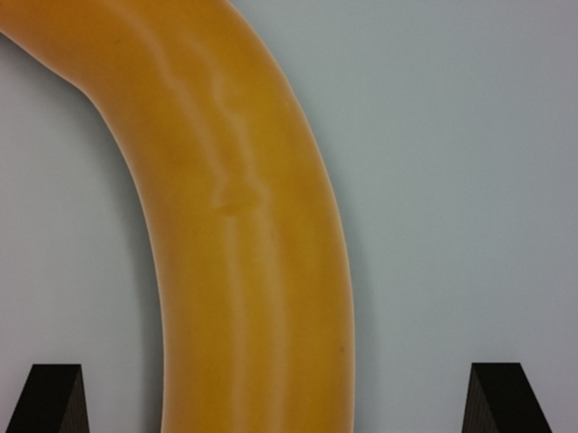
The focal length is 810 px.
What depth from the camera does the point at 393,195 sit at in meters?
0.205

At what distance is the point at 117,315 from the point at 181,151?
47 millimetres

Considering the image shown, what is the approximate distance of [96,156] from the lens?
0.186 m

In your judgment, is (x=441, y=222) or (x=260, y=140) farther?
(x=441, y=222)

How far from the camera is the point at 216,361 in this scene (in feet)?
0.477

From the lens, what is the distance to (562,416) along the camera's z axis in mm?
204

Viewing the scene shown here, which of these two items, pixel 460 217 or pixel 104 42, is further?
pixel 460 217

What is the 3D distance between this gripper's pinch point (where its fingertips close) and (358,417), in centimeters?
6.0

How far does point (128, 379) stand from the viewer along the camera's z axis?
0.178m

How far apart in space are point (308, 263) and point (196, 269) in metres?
0.021

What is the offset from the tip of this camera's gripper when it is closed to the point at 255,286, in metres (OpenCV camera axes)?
(-0.004, -0.019, 0.013)

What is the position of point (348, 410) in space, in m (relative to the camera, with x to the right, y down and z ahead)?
(0.011, 0.037, 0.153)

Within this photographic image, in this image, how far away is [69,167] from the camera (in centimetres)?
18.4

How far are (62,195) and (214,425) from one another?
0.069m

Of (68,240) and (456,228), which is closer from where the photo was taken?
(68,240)

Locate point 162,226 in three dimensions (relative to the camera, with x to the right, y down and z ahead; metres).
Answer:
(-0.025, 0.002, 0.159)

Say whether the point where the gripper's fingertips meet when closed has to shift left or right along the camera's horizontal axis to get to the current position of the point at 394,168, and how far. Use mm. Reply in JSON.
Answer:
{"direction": "right", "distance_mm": 29}

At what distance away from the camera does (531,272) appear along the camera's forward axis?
211 mm

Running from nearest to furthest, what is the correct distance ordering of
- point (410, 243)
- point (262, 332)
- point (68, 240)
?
1. point (262, 332)
2. point (68, 240)
3. point (410, 243)

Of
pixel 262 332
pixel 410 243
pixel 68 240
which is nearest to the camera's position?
pixel 262 332

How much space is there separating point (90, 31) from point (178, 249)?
4.7 centimetres

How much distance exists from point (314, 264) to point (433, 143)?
0.239ft

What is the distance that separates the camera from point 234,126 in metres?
0.154

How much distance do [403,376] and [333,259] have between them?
0.052 m

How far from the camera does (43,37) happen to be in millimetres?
164

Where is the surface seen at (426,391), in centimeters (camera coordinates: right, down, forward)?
(3.3, 4.2, 19.6)
